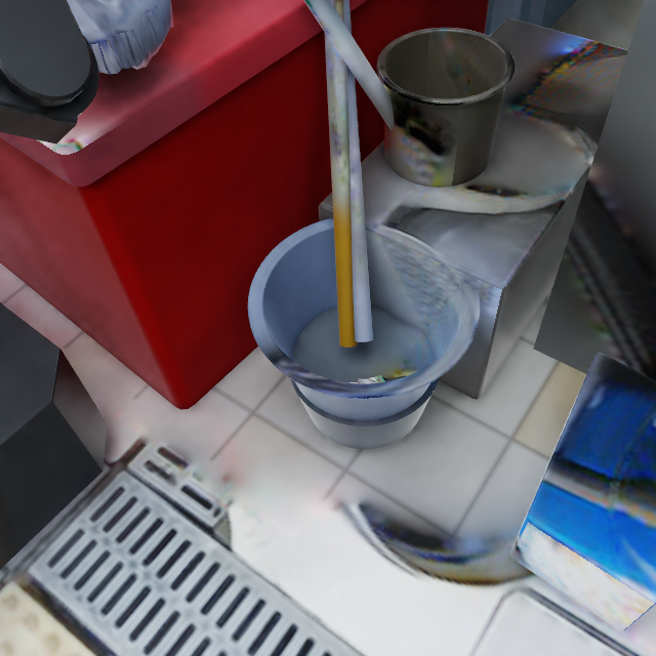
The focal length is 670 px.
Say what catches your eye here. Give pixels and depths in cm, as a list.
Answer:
- light grey pole (358, 227): 98.0 cm
- dark metal bucket (439, 83): 109.3 cm
- yellow-white pole (343, 271): 99.3 cm
- blue-grey bucket (302, 342): 109.5 cm

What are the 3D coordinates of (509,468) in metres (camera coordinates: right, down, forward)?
(0.288, 0.223, 1.066)

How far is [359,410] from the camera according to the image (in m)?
0.959

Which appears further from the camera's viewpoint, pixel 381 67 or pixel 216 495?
pixel 216 495

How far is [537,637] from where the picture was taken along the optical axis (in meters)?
0.913

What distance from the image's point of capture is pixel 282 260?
3.284 feet

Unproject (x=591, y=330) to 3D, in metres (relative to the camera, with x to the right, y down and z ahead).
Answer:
(0.426, 0.004, 1.087)

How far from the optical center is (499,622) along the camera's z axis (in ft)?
3.041

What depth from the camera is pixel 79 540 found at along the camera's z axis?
1029 mm

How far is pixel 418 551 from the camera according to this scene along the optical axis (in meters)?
0.992

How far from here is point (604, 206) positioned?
2.995 ft

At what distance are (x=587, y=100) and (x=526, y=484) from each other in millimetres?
661

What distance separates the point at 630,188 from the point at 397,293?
0.368 meters

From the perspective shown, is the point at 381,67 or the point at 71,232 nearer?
the point at 71,232

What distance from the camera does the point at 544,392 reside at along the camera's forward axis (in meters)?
1.149

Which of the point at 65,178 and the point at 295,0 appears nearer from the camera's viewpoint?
the point at 65,178

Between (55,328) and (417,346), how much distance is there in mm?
701

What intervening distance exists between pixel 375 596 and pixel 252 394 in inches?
15.68
